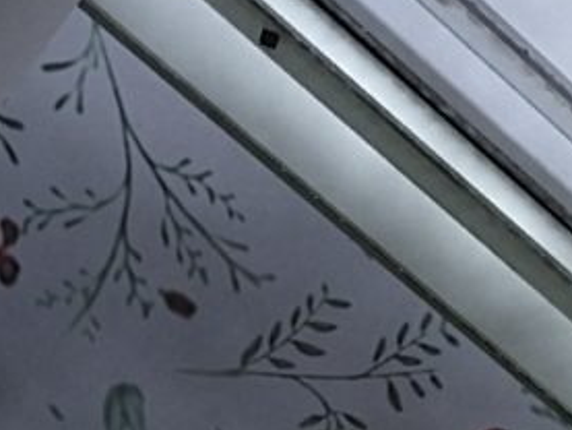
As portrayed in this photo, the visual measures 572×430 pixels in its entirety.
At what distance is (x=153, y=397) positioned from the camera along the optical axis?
5.13 inches

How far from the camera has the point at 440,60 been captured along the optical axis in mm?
129

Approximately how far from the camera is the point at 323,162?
0.486 ft

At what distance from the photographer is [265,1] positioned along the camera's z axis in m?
0.15

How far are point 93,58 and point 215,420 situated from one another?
0.09 m

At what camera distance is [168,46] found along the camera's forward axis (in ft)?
0.51

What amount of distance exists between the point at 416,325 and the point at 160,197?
0.07 m

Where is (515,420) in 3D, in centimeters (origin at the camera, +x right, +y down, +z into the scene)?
(6.0, 5.3, 11.7)

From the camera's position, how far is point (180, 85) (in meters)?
0.16

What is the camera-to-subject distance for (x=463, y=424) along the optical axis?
0.12 metres

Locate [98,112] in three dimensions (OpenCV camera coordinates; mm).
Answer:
(-43, -22, 136)

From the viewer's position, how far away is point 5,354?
5.37 inches

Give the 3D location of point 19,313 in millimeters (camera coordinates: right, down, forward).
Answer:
(-66, 27, 136)

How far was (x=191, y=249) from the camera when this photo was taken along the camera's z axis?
0.431ft

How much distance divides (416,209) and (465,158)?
2.0 cm
